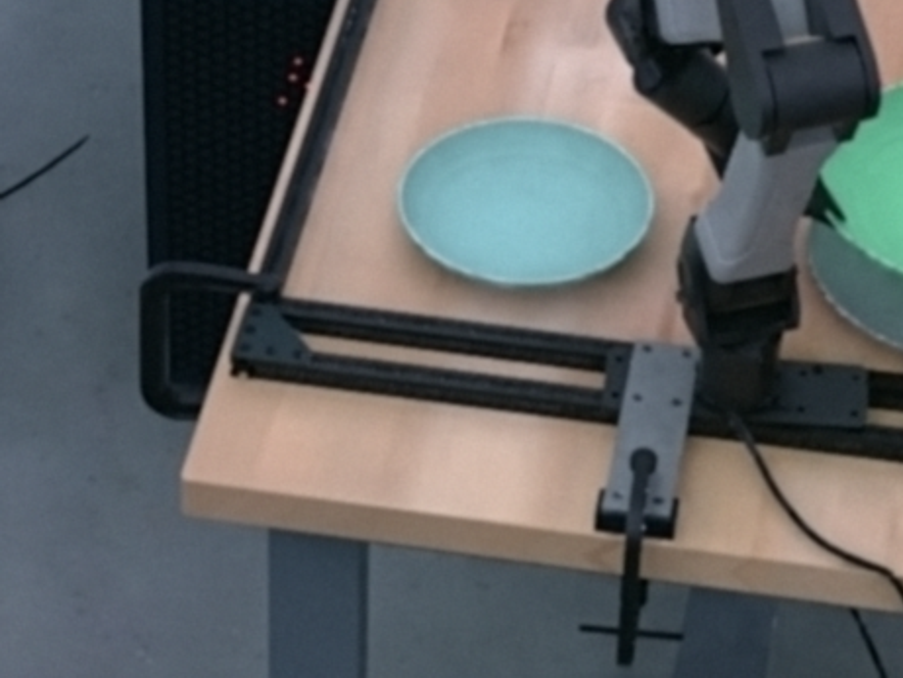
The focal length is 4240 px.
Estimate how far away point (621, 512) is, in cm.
309.0
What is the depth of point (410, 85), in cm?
348.2
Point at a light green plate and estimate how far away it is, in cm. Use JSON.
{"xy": [496, 183], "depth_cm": 338.9}
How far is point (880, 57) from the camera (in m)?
3.576
